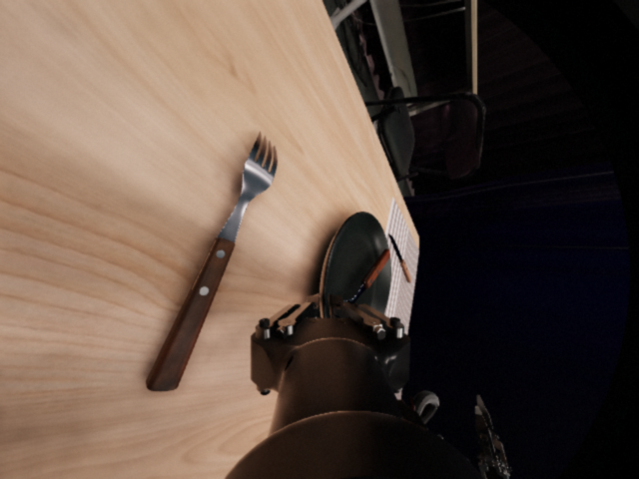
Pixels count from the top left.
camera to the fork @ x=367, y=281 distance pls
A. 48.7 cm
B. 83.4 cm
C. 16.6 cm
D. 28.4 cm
D
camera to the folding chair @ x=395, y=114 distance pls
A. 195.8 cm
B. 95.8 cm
B
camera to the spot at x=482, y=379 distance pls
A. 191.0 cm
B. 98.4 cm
B
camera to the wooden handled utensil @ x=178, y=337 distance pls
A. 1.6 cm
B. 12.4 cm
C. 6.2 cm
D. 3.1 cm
B
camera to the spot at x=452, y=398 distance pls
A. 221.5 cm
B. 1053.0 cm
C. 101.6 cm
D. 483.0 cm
C
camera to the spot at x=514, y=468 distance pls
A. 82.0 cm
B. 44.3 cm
A
